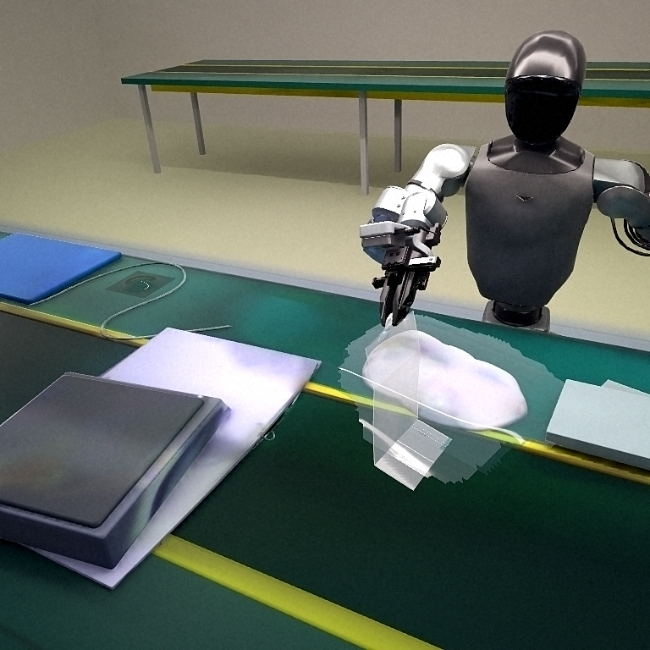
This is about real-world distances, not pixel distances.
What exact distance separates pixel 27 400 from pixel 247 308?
1.486ft

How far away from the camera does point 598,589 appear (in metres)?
0.694

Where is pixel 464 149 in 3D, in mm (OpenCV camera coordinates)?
(240, -303, 1090)

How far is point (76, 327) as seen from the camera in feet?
4.217

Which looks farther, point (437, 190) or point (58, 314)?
point (58, 314)

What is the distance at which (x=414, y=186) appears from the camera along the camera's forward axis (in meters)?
1.068

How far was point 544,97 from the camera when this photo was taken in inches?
36.62

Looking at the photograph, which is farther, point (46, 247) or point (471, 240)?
point (46, 247)

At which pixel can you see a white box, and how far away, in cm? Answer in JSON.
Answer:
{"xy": [600, 418], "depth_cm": 89.9}

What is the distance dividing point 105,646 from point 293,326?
0.689 metres

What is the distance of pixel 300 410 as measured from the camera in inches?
39.73

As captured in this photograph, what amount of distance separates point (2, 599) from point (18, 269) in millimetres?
998

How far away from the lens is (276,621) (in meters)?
0.677

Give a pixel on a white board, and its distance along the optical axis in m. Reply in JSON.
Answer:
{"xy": [250, 368], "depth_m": 1.106}

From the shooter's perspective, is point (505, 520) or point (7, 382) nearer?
point (505, 520)

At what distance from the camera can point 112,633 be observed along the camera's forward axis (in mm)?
676

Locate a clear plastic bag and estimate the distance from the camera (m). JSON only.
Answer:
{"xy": [401, 353], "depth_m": 0.842}

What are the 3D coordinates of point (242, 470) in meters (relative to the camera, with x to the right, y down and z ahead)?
(-0.117, 0.206, 0.894)

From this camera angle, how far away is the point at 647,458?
0.825 metres

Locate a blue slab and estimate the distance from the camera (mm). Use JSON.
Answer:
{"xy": [48, 271], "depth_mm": 1510}

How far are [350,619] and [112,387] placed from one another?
0.511m
